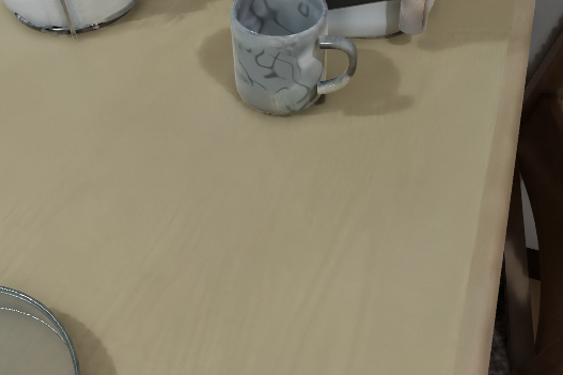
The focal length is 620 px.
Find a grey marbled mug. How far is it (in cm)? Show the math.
Position in the image: (285, 82)
Opposite edges: (233, 51), (351, 41)
Apparent size = sqrt((351 - 233)^2 + (51 - 41)^2) = 118 px
Real size ≈ 11.6 cm
Depth = focal length * real size / apparent size = 620 * 11.6 / 118 = 60.9 cm
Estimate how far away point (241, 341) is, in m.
0.483
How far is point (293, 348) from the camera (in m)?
0.478
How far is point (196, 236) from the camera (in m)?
0.548
